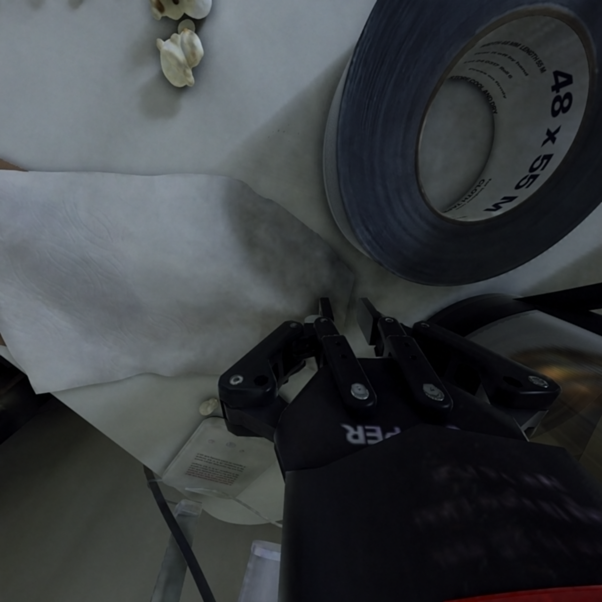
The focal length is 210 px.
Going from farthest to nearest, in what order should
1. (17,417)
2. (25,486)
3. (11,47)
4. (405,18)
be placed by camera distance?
(17,417)
(25,486)
(11,47)
(405,18)

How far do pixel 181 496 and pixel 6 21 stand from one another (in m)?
0.728

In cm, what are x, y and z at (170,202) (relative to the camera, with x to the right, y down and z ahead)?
(-8.9, -6.6, 13.9)

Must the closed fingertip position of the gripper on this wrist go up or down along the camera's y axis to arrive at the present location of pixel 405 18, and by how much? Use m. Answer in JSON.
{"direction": "up", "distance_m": 0.115}

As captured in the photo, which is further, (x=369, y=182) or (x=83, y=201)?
(x=83, y=201)

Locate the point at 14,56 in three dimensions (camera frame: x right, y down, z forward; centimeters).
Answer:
(-15.6, -13.3, 11.2)

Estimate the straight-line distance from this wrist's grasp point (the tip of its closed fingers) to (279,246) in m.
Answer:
0.071

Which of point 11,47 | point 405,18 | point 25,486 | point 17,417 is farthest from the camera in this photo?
point 17,417

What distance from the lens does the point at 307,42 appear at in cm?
11.4

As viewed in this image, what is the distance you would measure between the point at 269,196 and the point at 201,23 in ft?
0.288

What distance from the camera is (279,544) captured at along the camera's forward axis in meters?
0.123

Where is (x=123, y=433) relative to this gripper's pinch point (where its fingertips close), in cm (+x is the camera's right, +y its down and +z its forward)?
(-25.2, 15.7, 8.1)

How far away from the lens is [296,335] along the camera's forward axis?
114mm

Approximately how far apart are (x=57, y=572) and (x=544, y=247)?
96.1cm

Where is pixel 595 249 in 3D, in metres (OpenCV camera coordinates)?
(0.251, -0.043, 0.175)

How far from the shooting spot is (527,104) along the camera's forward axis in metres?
0.113

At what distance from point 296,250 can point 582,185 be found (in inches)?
6.35

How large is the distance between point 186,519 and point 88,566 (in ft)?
1.330

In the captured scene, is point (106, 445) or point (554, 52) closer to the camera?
point (554, 52)

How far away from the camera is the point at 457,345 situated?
4.01 inches

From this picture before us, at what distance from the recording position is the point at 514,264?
12.6 cm

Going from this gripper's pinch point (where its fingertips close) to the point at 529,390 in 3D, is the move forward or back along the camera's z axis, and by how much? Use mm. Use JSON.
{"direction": "back", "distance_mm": 95}

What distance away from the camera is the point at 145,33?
0.110 metres

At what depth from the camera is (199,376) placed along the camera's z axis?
0.217 m

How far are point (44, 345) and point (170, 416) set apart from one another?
0.136 m

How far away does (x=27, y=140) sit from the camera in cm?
12.7

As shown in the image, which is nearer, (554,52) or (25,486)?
(554,52)
